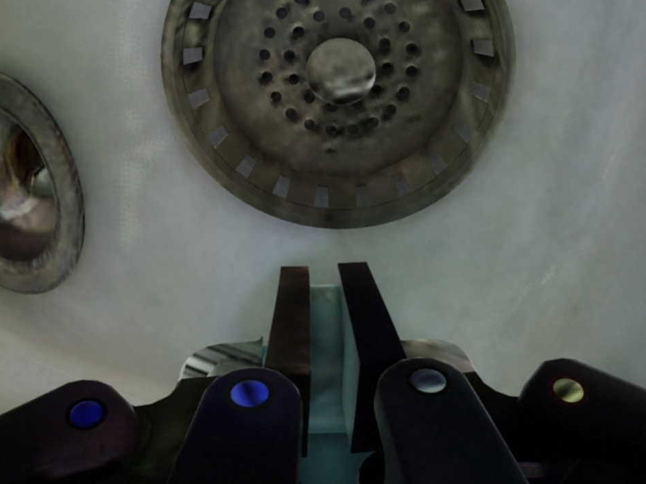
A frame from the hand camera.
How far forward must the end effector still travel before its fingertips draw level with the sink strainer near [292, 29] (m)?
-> 0.018 metres
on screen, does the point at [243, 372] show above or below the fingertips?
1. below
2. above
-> 1
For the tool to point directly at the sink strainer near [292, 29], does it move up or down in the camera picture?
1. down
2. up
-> 2
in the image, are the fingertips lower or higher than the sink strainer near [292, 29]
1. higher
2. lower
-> 2
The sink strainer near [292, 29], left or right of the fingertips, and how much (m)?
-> 0.007 metres to the left
